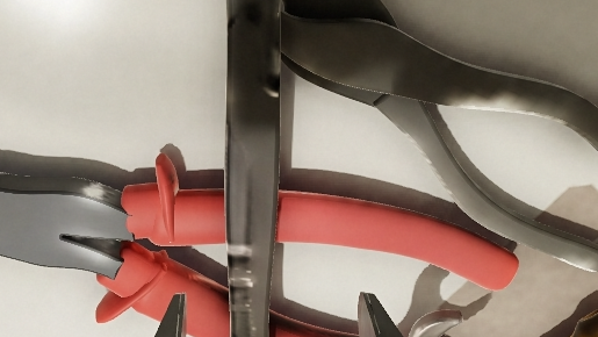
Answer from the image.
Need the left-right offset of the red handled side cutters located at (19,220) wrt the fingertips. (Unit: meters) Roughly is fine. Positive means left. +0.06
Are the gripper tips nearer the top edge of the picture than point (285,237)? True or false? False
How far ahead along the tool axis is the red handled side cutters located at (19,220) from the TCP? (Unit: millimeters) 50
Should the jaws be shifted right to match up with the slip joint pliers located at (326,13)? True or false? True
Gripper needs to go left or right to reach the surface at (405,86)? right
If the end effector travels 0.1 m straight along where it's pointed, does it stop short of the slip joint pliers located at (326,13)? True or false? False
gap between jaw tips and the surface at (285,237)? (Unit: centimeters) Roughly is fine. 6
